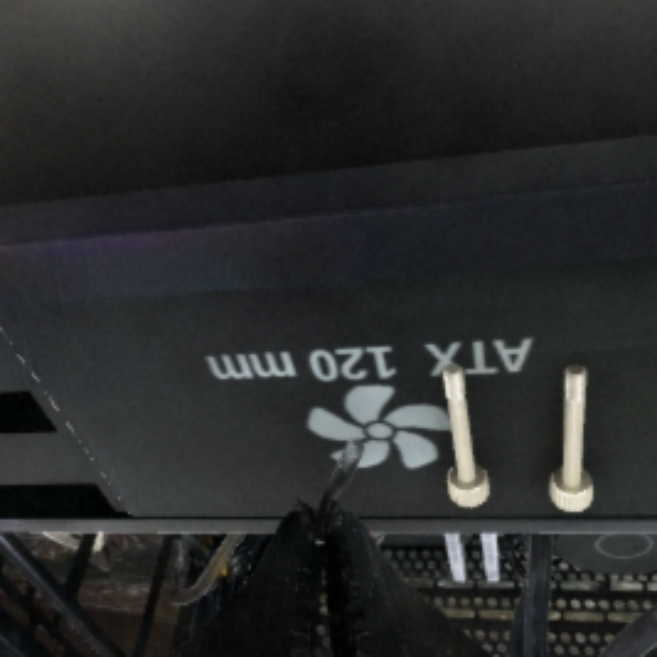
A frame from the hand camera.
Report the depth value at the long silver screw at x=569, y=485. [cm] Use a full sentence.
The picture puts the long silver screw at x=569, y=485 at a depth of 15.1 cm.

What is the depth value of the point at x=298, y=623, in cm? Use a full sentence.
The depth of the point at x=298, y=623 is 9.9 cm.

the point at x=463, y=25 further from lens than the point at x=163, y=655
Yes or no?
no

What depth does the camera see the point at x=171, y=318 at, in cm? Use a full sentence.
From the lens, the point at x=171, y=318 is about 13.5 cm away.

